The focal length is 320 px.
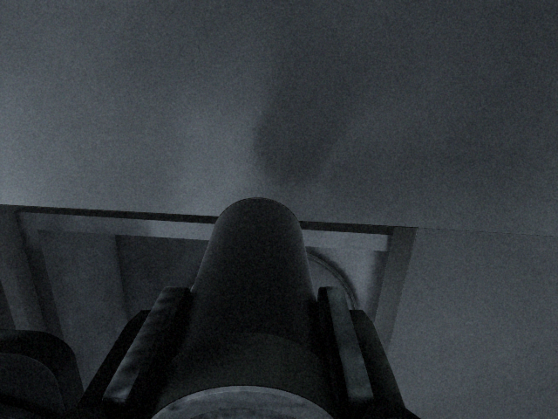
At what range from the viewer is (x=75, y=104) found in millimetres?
171

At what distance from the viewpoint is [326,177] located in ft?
0.602

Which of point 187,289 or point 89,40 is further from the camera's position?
point 89,40

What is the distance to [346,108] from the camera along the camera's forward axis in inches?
6.66

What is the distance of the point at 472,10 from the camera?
0.152m

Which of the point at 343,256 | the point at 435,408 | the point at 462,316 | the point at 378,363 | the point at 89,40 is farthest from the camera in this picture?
the point at 343,256

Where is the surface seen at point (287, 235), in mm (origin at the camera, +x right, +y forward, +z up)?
(3, 111, -9)

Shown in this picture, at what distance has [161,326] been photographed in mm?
76

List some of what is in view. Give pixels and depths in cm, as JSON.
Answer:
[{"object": "small black container", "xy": [268, 239], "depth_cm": 10.1}]

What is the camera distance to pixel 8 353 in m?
0.187

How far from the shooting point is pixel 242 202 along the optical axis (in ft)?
0.429

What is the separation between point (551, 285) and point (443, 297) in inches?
2.70

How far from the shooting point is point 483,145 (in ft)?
0.573

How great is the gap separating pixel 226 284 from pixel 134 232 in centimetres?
22.8

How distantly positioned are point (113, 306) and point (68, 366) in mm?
236

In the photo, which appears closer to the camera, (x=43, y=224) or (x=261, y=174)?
(x=261, y=174)

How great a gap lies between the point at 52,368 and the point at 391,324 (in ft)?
0.729

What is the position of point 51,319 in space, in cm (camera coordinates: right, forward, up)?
(-22.7, 31.6, -10.9)
